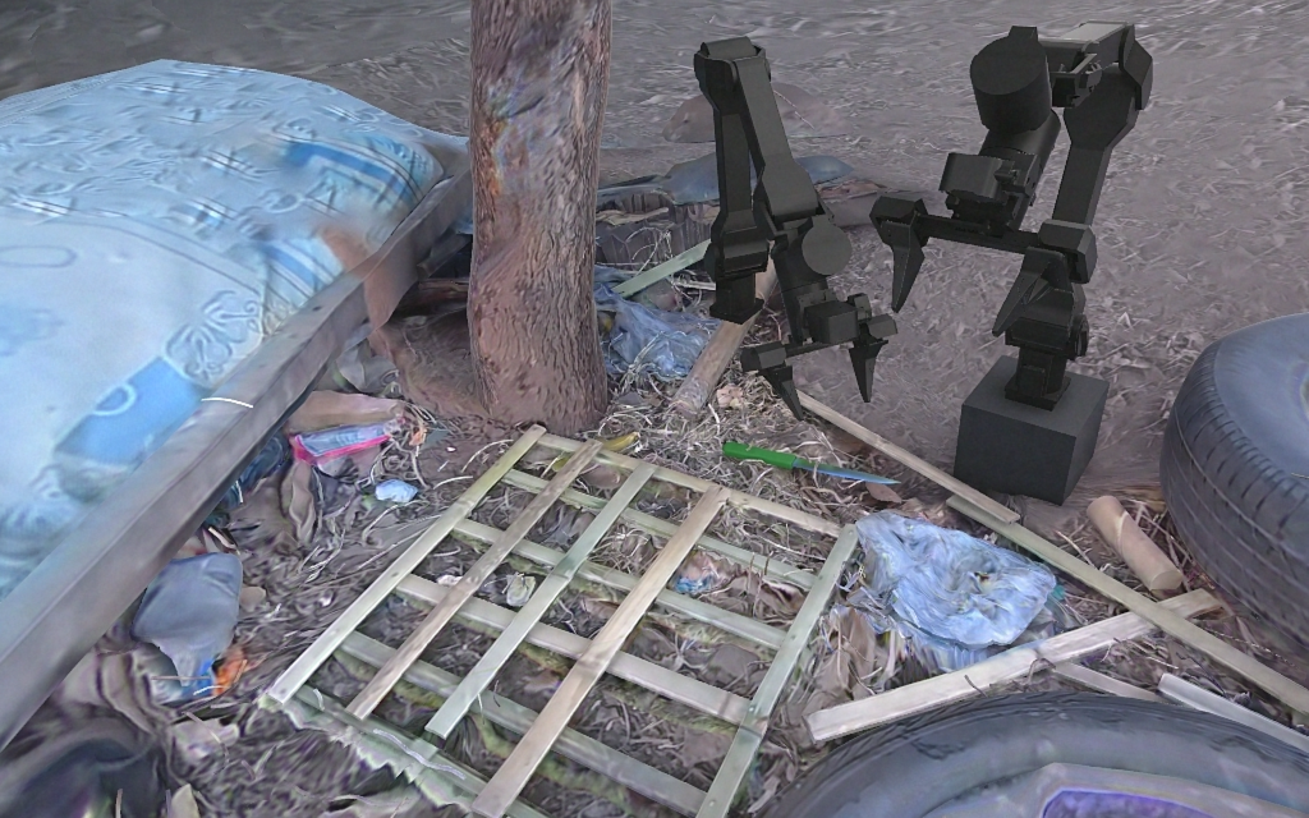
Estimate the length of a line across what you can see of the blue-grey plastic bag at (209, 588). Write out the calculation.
True span ≈ 13.4 cm
Edges: (161, 650), (235, 556)
Span in pixels = √((235 - 161)² + (650 - 556)²) = 120 px
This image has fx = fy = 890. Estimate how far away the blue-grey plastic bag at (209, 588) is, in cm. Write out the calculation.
Distance from the camera = focal length · true span / span in pixels = 890 · 13.4 / 120 = 99.4 cm
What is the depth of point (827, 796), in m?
0.610
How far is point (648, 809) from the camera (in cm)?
83.8
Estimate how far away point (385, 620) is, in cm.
106.3
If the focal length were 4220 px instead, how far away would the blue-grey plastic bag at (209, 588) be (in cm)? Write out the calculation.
Distance from the camera = focal length · true span / span in pixels = 4220 · 13.4 / 120 = 471.2 cm
